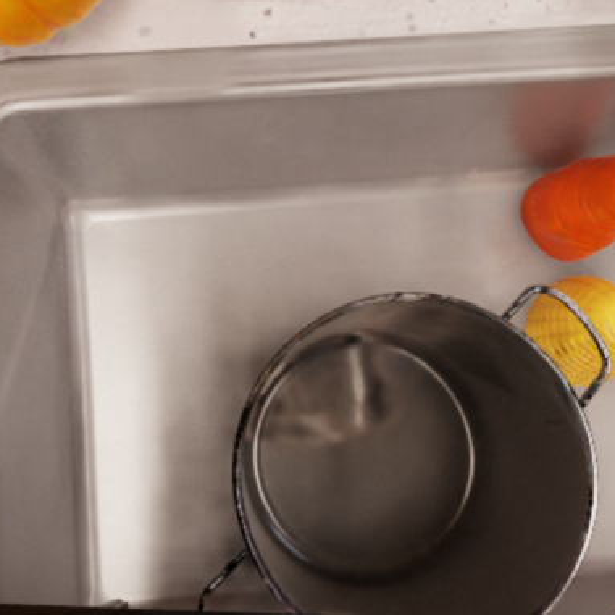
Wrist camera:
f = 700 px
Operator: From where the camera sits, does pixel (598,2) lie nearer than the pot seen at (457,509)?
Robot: yes
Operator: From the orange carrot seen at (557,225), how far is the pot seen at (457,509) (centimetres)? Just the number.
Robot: 10.1
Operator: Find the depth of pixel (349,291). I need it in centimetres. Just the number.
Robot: 25.4
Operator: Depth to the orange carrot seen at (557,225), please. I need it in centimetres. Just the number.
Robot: 24.1
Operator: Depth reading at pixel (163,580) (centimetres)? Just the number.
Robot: 23.3
